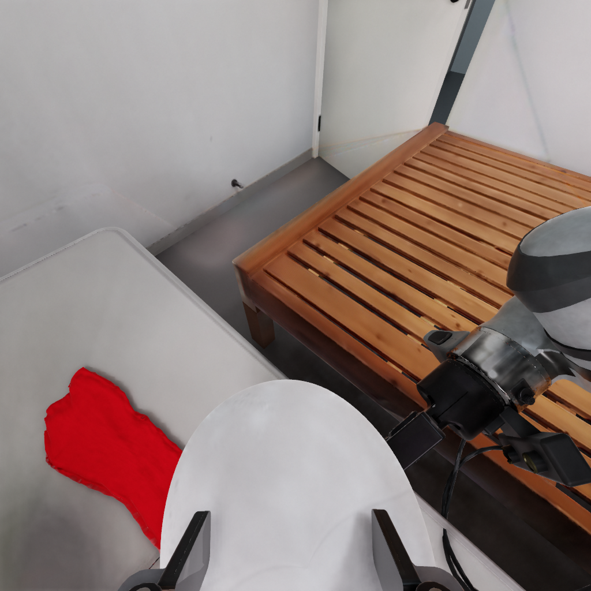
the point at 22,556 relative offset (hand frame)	31.3cm left, 17.3cm down, 21.8cm forward
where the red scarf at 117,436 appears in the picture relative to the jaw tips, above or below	above
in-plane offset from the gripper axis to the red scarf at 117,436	24.2cm left, 5.9cm down
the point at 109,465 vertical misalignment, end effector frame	9.0cm down
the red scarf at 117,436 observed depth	38.5cm
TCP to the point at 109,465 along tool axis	25.2cm
